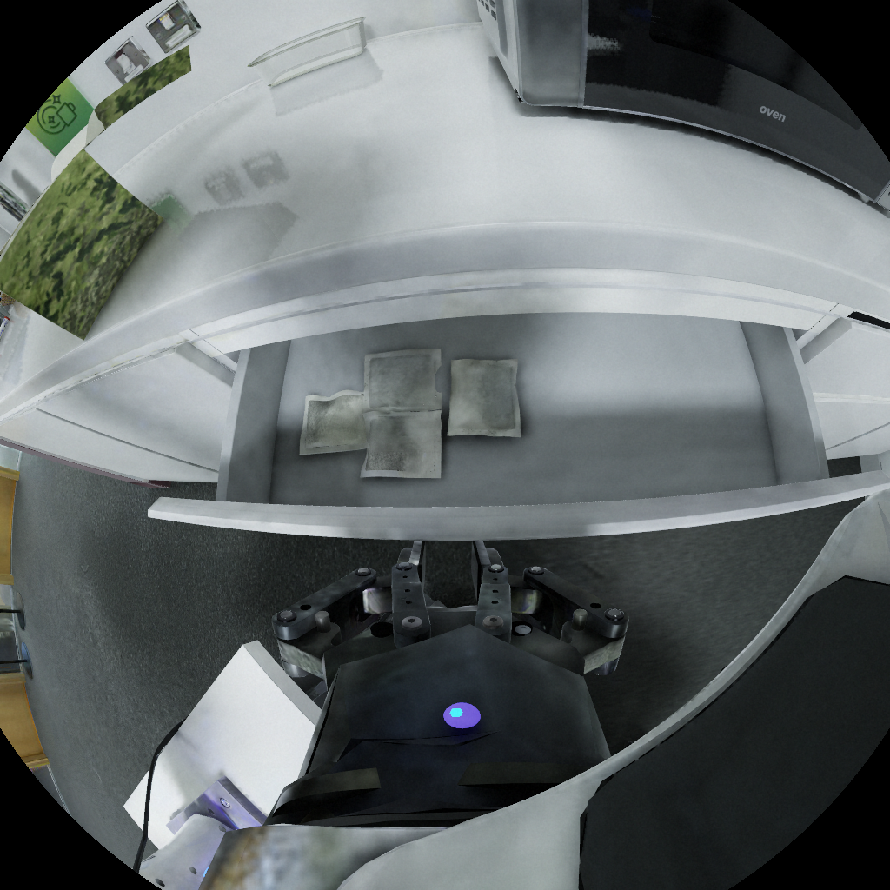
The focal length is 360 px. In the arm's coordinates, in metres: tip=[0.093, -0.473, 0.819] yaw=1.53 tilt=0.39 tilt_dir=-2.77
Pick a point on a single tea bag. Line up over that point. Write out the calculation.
Single tea bag: pixel (488, 407)
Going straight down, the gripper lands at: (492, 541)
Error right in the picture ≈ 0.021 m
Error up in the picture ≈ 0.123 m
Picture right, in the arm's axes = (cos(yaw), sin(yaw)) = (cos(1.53), sin(1.53)) = (0.041, 0.999)
Picture up, in the arm's axes = (-sin(yaw), cos(yaw)) = (-0.999, 0.041)
Move = error right × picture right + error up × picture up = 0.021 × (0.041, 0.999) + 0.123 × (-0.999, 0.041) = (-0.122, 0.026) m
New position = tip + move = (0.093, -0.473) + (-0.122, 0.026) = (-0.029, -0.447) m
Distance to move = √((-0.122)² + 0.026²) = 0.125 m
Already lined up (within 0.02 m)? 0.125 ≥ 0.02, so no
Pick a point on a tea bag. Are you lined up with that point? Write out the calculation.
Tea bag: pixel (324, 418)
Going straight down, the gripper lands at: (492, 541)
Error right in the picture ≈ -0.137 m
Error up in the picture ≈ 0.122 m
Picture right, in the arm's axes = (cos(yaw), sin(yaw)) = (cos(1.53), sin(1.53)) = (0.041, 0.999)
Picture up, in the arm's axes = (-sin(yaw), cos(yaw)) = (-0.999, 0.041)
Move = error right × picture right + error up × picture up = -0.137 × (0.041, 0.999) + 0.122 × (-0.999, 0.041) = (-0.127, -0.132) m
New position = tip + move = (0.093, -0.473) + (-0.127, -0.132) = (-0.034, -0.605) m
Distance to move = √((-0.127)² + (-0.132)²) = 0.183 m
Lined up (within 0.02 m)? 0.183 ≥ 0.02, so no
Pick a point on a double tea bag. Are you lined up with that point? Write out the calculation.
Double tea bag: pixel (394, 401)
Going straight down, the gripper lands at: (492, 541)
Error right in the picture ≈ -0.066 m
Error up in the picture ≈ 0.135 m
Picture right, in the arm's axes = (cos(yaw), sin(yaw)) = (cos(1.53), sin(1.53)) = (0.041, 0.999)
Picture up, in the arm's axes = (-sin(yaw), cos(yaw)) = (-0.999, 0.041)
Move = error right × picture right + error up × picture up = -0.066 × (0.041, 0.999) + 0.135 × (-0.999, 0.041) = (-0.138, -0.060) m
New position = tip + move = (0.093, -0.473) + (-0.138, -0.060) = (-0.045, -0.533) m
Distance to move = √((-0.138)² + (-0.060)²) = 0.150 m
Lined up (within 0.02 m)? 0.150 ≥ 0.02, so no
